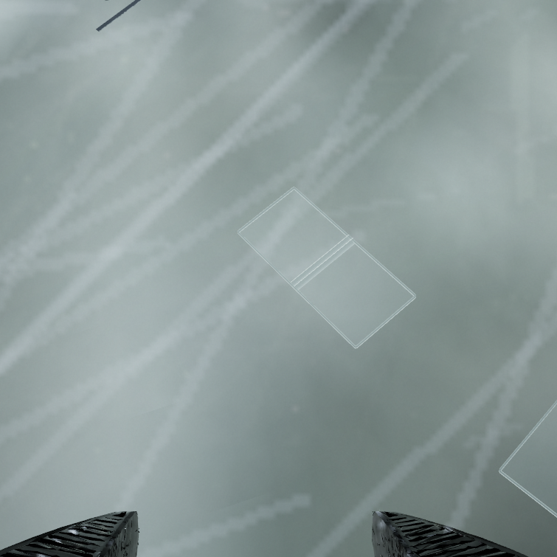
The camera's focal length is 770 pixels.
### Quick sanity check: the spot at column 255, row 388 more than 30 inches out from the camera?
No.

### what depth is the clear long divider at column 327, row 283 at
The camera is 17.9 inches from the clear long divider at column 327, row 283.

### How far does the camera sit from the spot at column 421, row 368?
The depth is 16.7 inches.

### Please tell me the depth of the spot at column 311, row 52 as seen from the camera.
Maybe 21.9 inches.

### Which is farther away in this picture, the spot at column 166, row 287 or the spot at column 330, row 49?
The spot at column 330, row 49 is further.

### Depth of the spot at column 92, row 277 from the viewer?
The camera is 19.2 inches from the spot at column 92, row 277.

